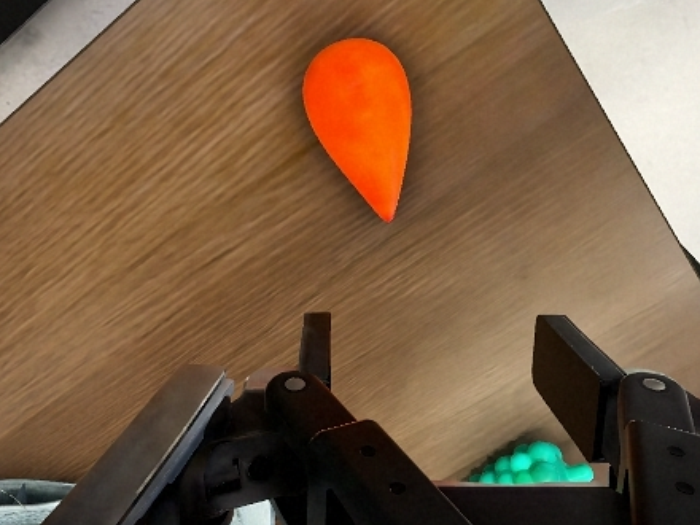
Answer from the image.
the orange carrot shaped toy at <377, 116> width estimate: 4 cm
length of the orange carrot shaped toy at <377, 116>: 6 cm
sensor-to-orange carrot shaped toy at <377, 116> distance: 21 cm
